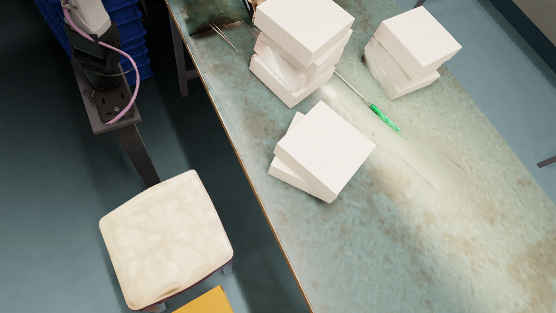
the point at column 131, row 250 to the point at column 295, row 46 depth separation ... 0.136 metres
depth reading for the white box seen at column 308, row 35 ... 0.671 metres
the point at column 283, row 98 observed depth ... 0.822 metres
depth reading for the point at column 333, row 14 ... 0.715 metres
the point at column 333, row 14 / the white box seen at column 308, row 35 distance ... 0.100 metres
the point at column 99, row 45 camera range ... 0.590 metres
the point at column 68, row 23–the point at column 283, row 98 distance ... 0.482 metres
